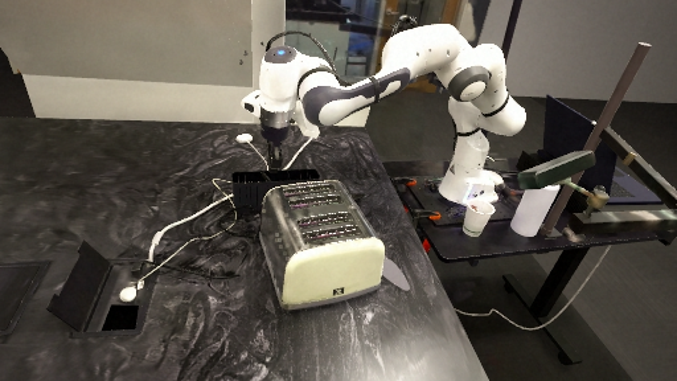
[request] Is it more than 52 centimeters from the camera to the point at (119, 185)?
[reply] Yep
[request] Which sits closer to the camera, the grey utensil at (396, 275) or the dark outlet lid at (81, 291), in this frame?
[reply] dark outlet lid
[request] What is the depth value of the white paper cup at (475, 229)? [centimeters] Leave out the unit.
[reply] 134
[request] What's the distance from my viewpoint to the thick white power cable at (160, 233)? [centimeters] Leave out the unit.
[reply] 102
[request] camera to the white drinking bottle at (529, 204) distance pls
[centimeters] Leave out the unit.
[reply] 133
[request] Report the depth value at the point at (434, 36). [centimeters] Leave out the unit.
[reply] 92
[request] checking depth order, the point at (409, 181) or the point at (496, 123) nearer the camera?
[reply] point at (496, 123)
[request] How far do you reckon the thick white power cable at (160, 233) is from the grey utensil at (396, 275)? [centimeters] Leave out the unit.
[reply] 62
